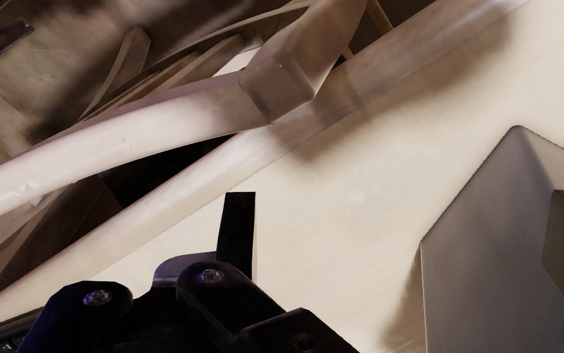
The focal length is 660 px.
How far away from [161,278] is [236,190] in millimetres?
359

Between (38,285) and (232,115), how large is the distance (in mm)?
298

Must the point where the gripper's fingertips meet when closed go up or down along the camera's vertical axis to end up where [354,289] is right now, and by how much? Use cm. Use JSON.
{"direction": "down", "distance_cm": 7.9}

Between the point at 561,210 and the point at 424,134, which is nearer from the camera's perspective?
the point at 561,210

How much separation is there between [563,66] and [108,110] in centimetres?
31.1

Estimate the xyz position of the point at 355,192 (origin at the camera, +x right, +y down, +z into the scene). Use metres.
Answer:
(0.053, 0.012, 0.476)

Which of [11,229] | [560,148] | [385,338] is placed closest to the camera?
[560,148]

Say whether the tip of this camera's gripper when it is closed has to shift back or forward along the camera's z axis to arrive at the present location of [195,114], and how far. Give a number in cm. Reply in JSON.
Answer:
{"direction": "forward", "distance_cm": 17.9}

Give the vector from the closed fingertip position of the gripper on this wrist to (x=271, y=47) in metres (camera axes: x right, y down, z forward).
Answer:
(-0.035, -0.079, 0.191)

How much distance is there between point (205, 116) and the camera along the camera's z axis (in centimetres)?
34.9

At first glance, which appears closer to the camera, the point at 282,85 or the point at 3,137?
the point at 282,85

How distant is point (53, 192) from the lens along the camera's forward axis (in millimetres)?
810

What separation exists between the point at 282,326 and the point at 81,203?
859 millimetres

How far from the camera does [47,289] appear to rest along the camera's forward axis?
1.813 ft

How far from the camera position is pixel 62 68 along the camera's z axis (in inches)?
51.08

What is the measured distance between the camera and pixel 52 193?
807mm

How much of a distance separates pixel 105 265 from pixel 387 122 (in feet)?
0.832

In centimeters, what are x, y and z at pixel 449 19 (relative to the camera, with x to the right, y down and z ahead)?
(10.3, -9.7, 41.1)

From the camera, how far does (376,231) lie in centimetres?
49.1

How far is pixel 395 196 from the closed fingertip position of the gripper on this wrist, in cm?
30.9

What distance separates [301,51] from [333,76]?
0.296 ft

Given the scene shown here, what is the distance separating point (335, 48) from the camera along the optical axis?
17.35 inches

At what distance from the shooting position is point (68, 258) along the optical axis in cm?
54.2

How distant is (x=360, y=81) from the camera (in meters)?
0.436

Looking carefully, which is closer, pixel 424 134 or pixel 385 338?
pixel 424 134

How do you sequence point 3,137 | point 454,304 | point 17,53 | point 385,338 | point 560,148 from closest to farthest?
point 454,304 < point 560,148 < point 385,338 < point 17,53 < point 3,137

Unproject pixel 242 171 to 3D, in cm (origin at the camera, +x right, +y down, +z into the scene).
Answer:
(-2.8, -0.3, 47.7)
